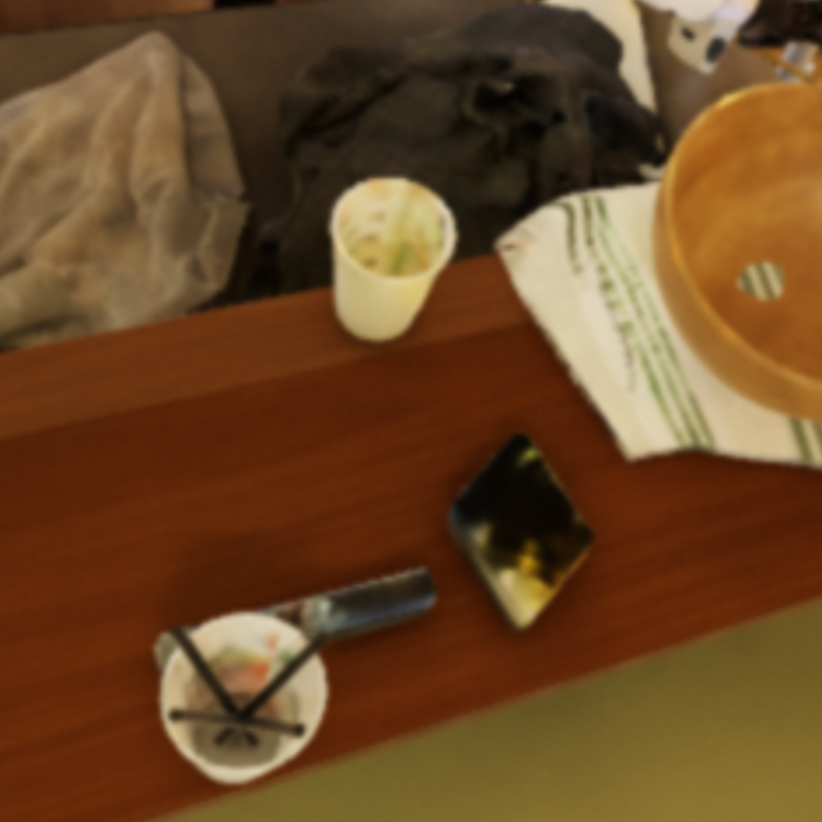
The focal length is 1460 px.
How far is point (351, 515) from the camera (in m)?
1.033
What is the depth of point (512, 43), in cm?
180.0
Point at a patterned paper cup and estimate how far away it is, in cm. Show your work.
Pixel: (379, 236)
Endpoints: (393, 178), (393, 335)
Size in pixels = 335 − 178 = 157 px
Real size ≈ 12.0 cm
Distance from the camera = focal length × real size / size in pixels = 1460 × 12.0 / 157 = 111.6 cm
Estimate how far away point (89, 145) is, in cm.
175.9
